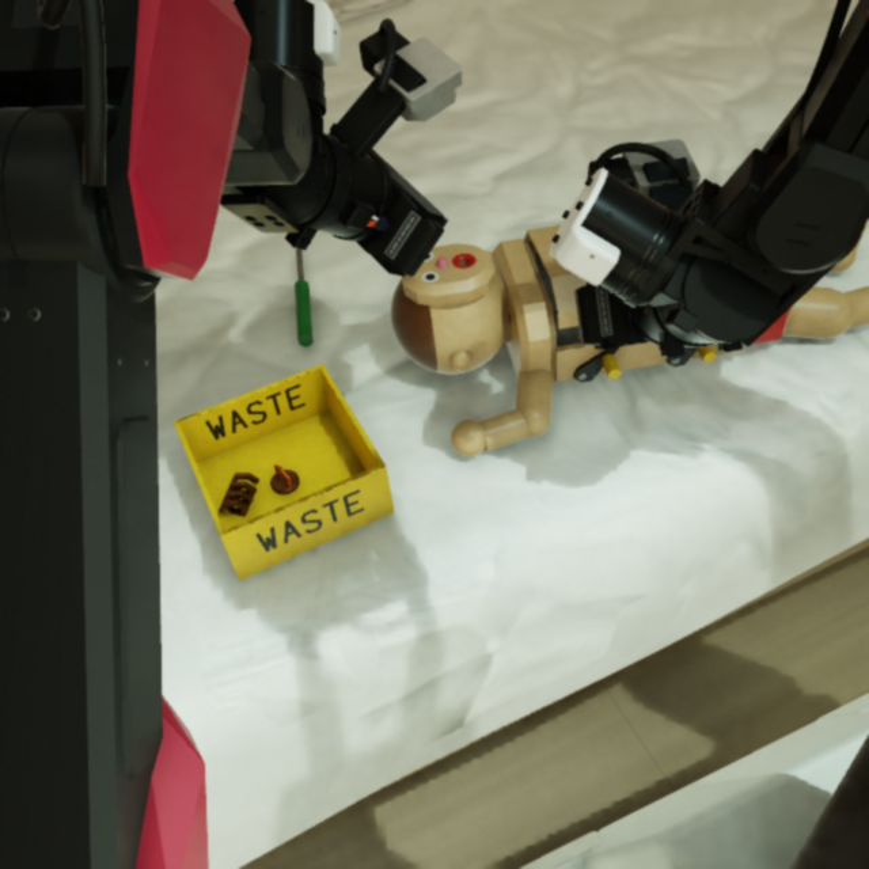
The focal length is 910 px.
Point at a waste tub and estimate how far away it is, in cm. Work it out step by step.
Pixel: (330, 503)
Opposite edges: (206, 501), (365, 433)
Apparent size = √((365 − 206)² + (501 − 433)²) = 173 px
True size ≈ 13.5 cm
Distance = focal length × true size ÷ apparent size = 910 × 13.5 ÷ 173 = 71.0 cm
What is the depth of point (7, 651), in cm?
28.6
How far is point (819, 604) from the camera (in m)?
1.280
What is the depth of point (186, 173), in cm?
29.8
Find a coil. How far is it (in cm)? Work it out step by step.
Pixel: (230, 496)
Opposite edges: (232, 513), (249, 473)
Apparent size = √((249 − 232)² + (513 − 473)²) = 43 px
True size ≈ 3.4 cm
Distance = focal length × true size ÷ apparent size = 910 × 3.4 ÷ 43 = 72.0 cm
